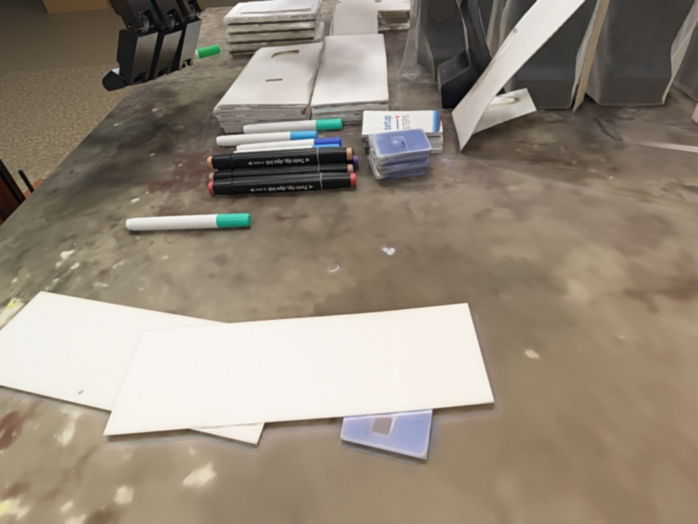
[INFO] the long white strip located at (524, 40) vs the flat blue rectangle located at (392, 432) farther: the long white strip
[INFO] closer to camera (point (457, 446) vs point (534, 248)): point (457, 446)
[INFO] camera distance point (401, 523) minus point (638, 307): -9.5 centimetres
